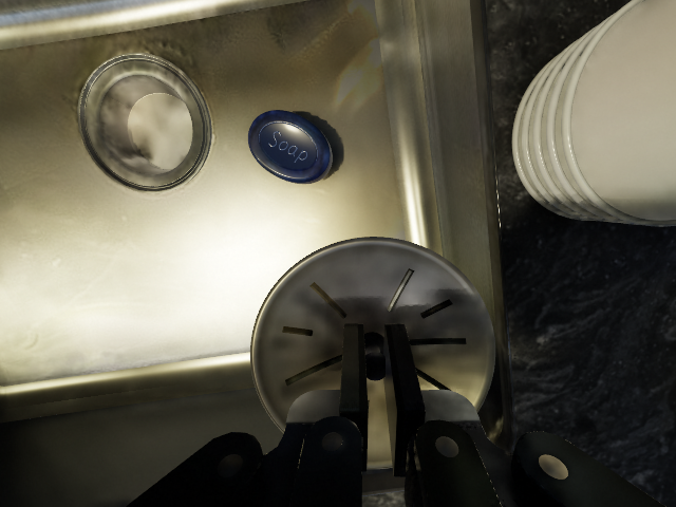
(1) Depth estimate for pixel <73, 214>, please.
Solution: About 320 mm.
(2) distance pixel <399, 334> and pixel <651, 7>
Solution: About 125 mm.
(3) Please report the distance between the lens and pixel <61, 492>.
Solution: About 234 mm.
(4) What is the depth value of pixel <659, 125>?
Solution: About 78 mm.
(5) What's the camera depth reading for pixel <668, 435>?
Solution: About 167 mm.
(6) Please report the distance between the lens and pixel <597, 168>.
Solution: About 102 mm.
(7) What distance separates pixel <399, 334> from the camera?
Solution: About 92 mm.
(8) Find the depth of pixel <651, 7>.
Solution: About 86 mm.
